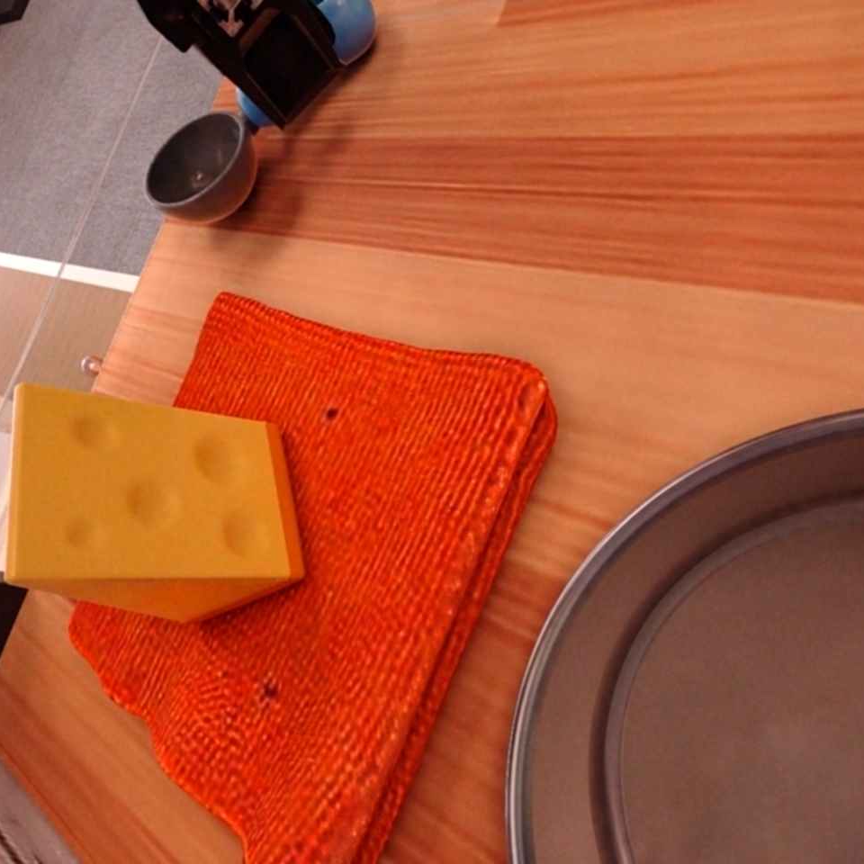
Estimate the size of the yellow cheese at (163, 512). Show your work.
True size ≈ 5.7 cm
Opposite edges: (9, 487), (299, 534)
Size in pixels = √((299 − 9)² + (534 − 487)²) = 294 px
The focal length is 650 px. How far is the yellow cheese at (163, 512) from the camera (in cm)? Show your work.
Depth = focal length × true size / size in pixels = 650 × 5.7 / 294 = 12.6 cm
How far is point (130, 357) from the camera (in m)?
0.210
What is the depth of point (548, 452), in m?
0.124
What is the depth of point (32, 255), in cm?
150.1
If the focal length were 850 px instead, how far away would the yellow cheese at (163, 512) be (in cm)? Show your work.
Depth = focal length × true size / size in pixels = 850 × 5.7 / 294 = 16.5 cm
